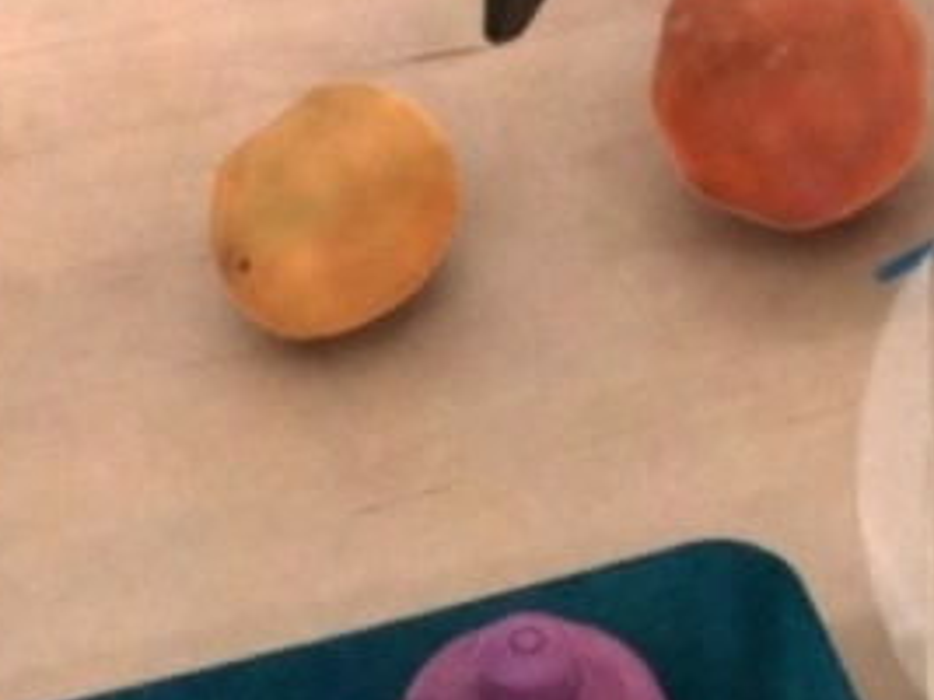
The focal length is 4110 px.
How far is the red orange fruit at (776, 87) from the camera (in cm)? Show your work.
True span ~ 7.1 cm
Edges: (665, 144), (917, 17)
Apparent span = sqrt((917 - 665)**2 + (144 - 17)**2) = 282 px
Distance from the camera = focal length * true span / apparent span = 4110 * 7.1 / 282 = 103.5 cm
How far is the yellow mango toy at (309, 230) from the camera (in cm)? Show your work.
True span ~ 7.1 cm
Edges: (228, 292), (443, 128)
Apparent span = sqrt((443 - 228)**2 + (292 - 128)**2) = 270 px
Distance from the camera = focal length * true span / apparent span = 4110 * 7.1 / 270 = 108.1 cm
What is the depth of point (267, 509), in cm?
101.9
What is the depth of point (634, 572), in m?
0.90
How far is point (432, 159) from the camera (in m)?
1.04
